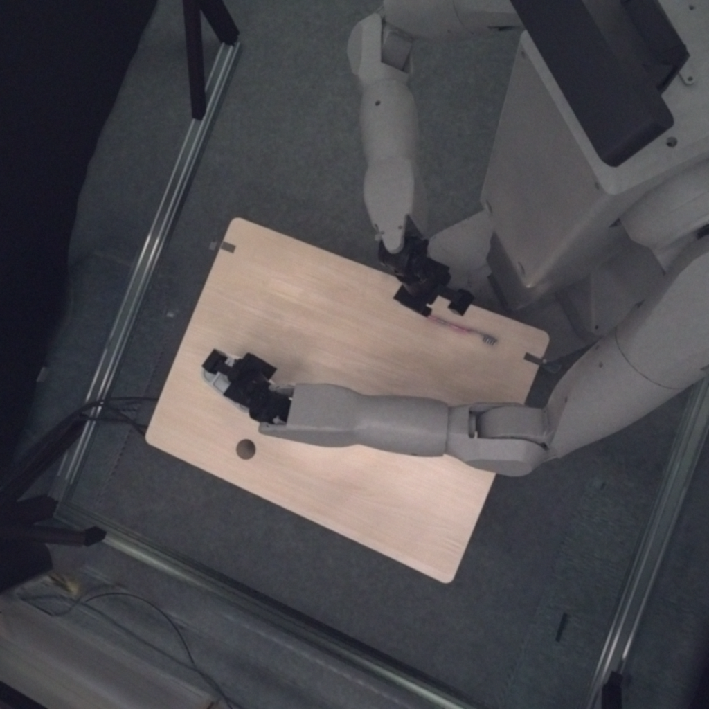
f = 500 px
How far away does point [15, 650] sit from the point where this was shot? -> approx. 1.56 m
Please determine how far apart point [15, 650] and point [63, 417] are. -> approx. 0.79 m
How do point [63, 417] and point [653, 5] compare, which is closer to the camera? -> point [653, 5]
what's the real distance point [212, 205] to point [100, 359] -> approx. 0.74 m
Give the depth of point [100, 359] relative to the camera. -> approx. 1.94 m
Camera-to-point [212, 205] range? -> approx. 1.92 m
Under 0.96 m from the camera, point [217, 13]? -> no
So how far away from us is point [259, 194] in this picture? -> approx. 1.89 m
